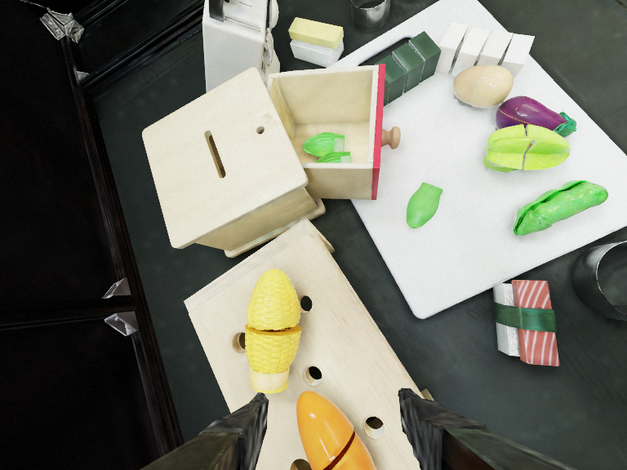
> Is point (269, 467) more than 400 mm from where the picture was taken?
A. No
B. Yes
A. No
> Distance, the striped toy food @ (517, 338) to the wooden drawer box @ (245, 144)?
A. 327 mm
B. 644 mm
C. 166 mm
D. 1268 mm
A. 327 mm
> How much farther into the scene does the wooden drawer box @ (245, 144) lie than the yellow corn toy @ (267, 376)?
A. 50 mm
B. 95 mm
B. 95 mm
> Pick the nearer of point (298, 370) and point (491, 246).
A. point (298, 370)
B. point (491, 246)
A. point (298, 370)
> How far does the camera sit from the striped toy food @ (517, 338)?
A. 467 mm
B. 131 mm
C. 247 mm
C. 247 mm
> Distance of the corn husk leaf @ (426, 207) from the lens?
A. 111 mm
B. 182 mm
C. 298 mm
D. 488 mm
C. 298 mm
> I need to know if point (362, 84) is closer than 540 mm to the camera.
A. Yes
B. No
A. Yes
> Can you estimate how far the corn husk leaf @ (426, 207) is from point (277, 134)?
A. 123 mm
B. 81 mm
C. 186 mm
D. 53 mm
C. 186 mm
